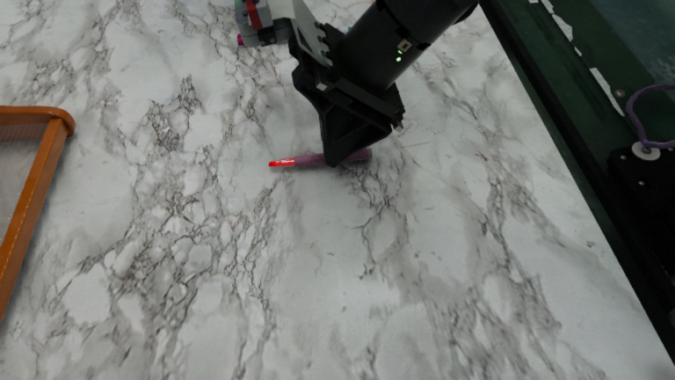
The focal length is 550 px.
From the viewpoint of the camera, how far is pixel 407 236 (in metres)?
0.497

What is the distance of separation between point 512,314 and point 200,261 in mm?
270

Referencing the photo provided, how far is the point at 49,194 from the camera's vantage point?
0.541 m

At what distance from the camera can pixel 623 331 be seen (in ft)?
1.425

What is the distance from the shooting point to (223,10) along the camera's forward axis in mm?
733

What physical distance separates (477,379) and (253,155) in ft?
0.995

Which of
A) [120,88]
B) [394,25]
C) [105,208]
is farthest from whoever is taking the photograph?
[120,88]

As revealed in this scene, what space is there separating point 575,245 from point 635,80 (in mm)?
252

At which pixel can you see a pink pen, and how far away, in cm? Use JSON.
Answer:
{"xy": [309, 159], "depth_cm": 54.5}

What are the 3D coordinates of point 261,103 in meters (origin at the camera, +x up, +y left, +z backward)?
(0.097, 0.085, -0.615)

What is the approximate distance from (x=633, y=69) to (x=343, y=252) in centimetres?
41.2

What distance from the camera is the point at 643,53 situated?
0.649 metres

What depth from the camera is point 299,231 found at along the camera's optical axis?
0.504 meters

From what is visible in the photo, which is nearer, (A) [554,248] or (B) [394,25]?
(B) [394,25]

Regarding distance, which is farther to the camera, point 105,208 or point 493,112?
point 493,112

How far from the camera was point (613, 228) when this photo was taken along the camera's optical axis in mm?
516

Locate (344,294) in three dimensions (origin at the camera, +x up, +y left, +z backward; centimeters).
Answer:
(-8.8, -0.6, -46.3)

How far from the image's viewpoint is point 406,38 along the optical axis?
42.0 cm
